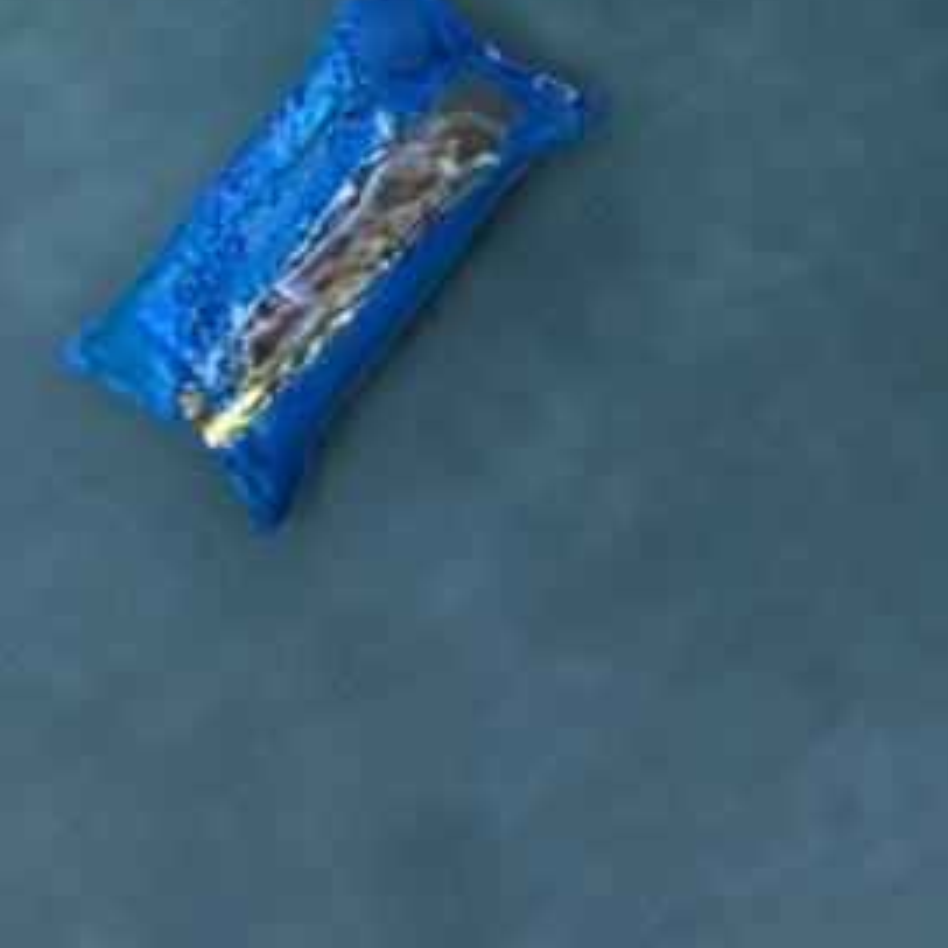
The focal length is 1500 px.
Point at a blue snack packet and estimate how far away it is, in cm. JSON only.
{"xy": [313, 215], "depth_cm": 30.3}
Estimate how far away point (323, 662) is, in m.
0.331
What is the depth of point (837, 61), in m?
0.335
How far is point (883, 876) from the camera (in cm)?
31.5
